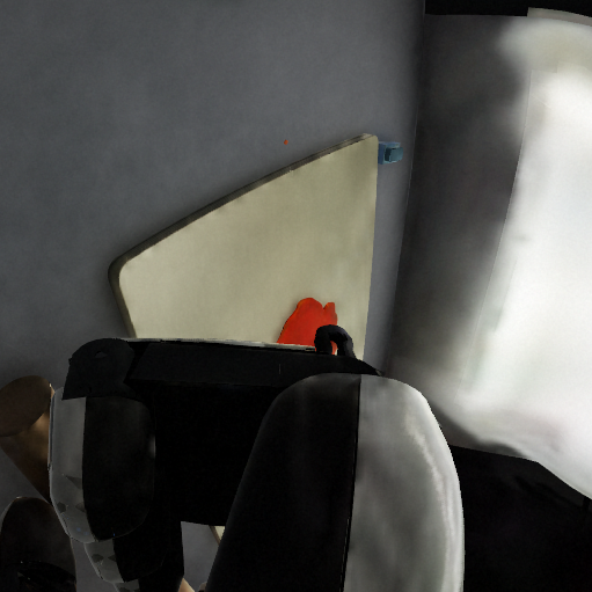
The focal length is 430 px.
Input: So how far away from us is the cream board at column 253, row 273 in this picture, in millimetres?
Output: 229mm or so.
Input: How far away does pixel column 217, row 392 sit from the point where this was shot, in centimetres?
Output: That's 8.7cm.
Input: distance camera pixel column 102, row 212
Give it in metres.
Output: Pixel column 102, row 212 sits about 0.149m away.
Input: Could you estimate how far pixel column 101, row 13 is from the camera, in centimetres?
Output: The camera is 11.8cm from pixel column 101, row 13.
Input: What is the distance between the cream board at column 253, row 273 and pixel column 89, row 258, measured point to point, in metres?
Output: I'd say 0.096m.
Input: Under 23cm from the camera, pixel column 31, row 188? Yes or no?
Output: yes
